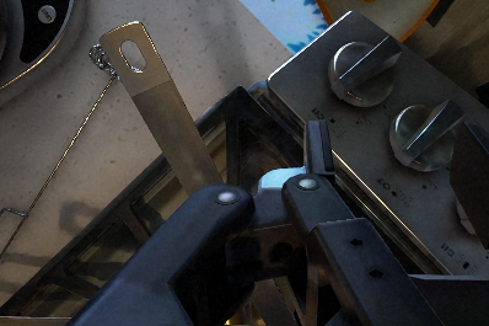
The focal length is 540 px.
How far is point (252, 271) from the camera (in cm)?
12.4
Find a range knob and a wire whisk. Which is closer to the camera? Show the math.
Range knob: pixel (360, 69), depth ≈ 39.3 cm
Wire whisk: pixel (97, 103), depth ≈ 43.8 cm
Comparison: 39.3 < 43.8
Closer: range knob
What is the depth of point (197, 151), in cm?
25.7
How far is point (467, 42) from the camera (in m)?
1.340
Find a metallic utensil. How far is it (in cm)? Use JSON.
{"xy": [160, 102], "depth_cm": 24.3}
